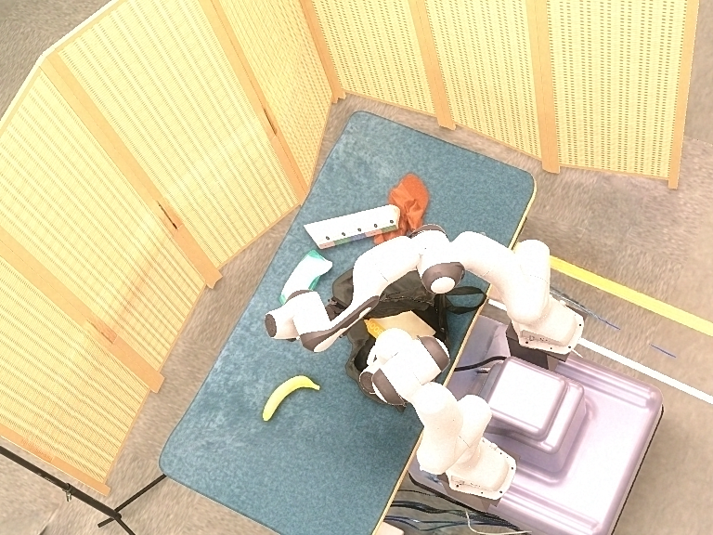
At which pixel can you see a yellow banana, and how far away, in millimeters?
[294,384], 4083 millimeters

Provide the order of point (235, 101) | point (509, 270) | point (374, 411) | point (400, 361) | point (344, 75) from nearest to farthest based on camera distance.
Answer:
1. point (400, 361)
2. point (509, 270)
3. point (374, 411)
4. point (235, 101)
5. point (344, 75)

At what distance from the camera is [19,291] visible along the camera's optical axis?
3853mm

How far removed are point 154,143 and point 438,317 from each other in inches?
42.73

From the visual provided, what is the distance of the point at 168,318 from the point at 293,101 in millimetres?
945

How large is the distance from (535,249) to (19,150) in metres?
1.501

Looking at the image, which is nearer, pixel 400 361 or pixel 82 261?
pixel 400 361

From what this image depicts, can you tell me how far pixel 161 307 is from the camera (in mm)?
4762

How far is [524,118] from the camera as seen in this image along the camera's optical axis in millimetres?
4731

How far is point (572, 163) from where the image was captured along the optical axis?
193.66 inches

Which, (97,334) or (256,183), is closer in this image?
(97,334)

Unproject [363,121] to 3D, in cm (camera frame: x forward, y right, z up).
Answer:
(443.1, 2.4, 50.7)

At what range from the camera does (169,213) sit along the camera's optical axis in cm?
453.2

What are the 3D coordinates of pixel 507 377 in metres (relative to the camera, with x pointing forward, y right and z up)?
(3.967, 0.468, -0.341)

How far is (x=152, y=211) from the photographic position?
4429 millimetres

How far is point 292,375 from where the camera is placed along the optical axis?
4.129 m

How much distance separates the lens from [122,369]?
464.9 centimetres

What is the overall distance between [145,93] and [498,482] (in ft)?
5.264
